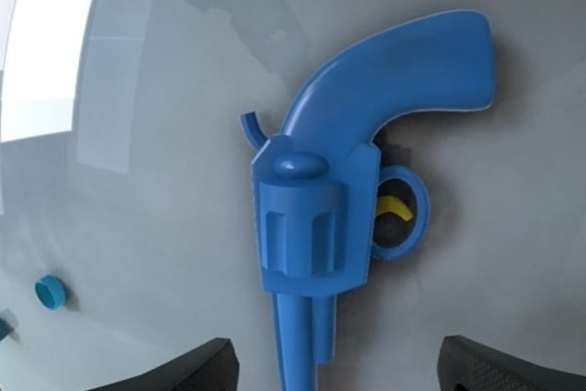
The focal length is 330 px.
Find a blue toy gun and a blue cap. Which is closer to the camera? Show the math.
Blue toy gun: pixel (326, 217), depth ≈ 10.0 cm
Blue cap: pixel (47, 284), depth ≈ 13.2 cm
Compare the depths: 10.0 < 13.2
Closer to the camera: blue toy gun
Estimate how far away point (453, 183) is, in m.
0.121
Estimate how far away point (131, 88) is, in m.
0.116
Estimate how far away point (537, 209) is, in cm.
12.2
